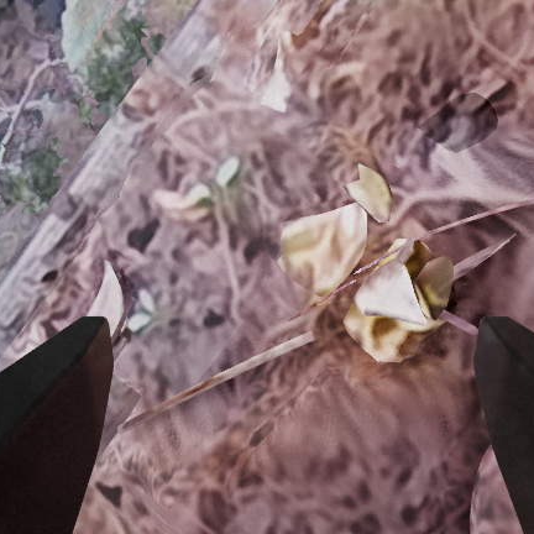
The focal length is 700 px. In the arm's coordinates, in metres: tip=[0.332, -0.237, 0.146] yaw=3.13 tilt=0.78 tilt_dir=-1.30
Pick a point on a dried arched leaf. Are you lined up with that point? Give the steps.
Dried arched leaf: pixel (287, 58)
Going straight down, the gripper lands at: (377, 389)
Offset right in the image ≈ -0.034 m
Offset up in the image ≈ 0.134 m
Image right, in the arm's axes = (cos(yaw), sin(yaw)) = (cos(3.13), sin(3.13)) = (-1.000, 0.012)
Image up, in the arm's axes = (-sin(yaw), cos(yaw)) = (-0.012, -1.000)
Move = offset right * image right + offset up * image up = -0.034 * (-1.000, 0.012) + 0.134 * (-0.012, -1.000) = (0.032, -0.134) m
Target = tip + move = (0.332, -0.237) + (0.032, -0.134) = (0.364, -0.371) m
Distance to move = sqrt(0.032^2 + (-0.134)^2) = 0.138 m
Lined up (within 0.02 m)? 0.138 >= 0.02, so no
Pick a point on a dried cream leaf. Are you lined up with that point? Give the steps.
Dried cream leaf: pixel (322, 265)
Going straight down, the gripper lands at: (377, 389)
Offset right in the image ≈ -0.021 m
Offset up in the image ≈ 0.047 m
Image right, in the arm's axes = (cos(yaw), sin(yaw)) = (cos(3.13), sin(3.13)) = (-1.000, 0.012)
Image up, in the arm's axes = (-sin(yaw), cos(yaw)) = (-0.012, -1.000)
Move = offset right * image right + offset up * image up = -0.021 * (-1.000, 0.012) + 0.047 * (-0.012, -1.000) = (0.020, -0.047) m
Target = tip + move = (0.332, -0.237) + (0.020, -0.047) = (0.352, -0.284) m
Distance to move = sqrt(0.020^2 + (-0.047)^2) = 0.051 m
Lined up (within 0.02 m)? 0.051 >= 0.02, so no
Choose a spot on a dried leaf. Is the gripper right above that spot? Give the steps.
Dried leaf: pixel (381, 197)
Going straight down, the gripper lands at: (377, 389)
Offset right in the image ≈ 0.002 m
Offset up in the image ≈ 0.070 m
Image right, in the arm's axes = (cos(yaw), sin(yaw)) = (cos(3.13), sin(3.13)) = (-1.000, 0.012)
Image up, in the arm's axes = (-sin(yaw), cos(yaw)) = (-0.012, -1.000)
Move = offset right * image right + offset up * image up = 0.002 * (-1.000, 0.012) + 0.070 * (-0.012, -1.000) = (-0.003, -0.070) m
Target = tip + move = (0.332, -0.237) + (-0.003, -0.070) = (0.329, -0.307) m
Distance to move = sqrt((-0.003)^2 + (-0.070)^2) = 0.070 m
Lined up (within 0.02 m)? 0.070 >= 0.02, so no
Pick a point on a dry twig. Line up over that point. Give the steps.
Dry twig: pixel (220, 378)
Going straight down, the gripper lands at: (377, 389)
Offset right in the image ≈ -0.058 m
Offset up in the image ≈ 0.007 m
Image right, in the arm's axes = (cos(yaw), sin(yaw)) = (cos(3.13), sin(3.13)) = (-1.000, 0.012)
Image up, in the arm's axes = (-sin(yaw), cos(yaw)) = (-0.012, -1.000)
Move = offset right * image right + offset up * image up = -0.058 * (-1.000, 0.012) + 0.007 * (-0.012, -1.000) = (0.058, -0.008) m
Target = tip + move = (0.332, -0.237) + (0.058, -0.008) = (0.390, -0.245) m
Distance to move = sqrt(0.058^2 + (-0.008)^2) = 0.059 m
Lined up already (within 0.02 m)? 0.059 >= 0.02, so no
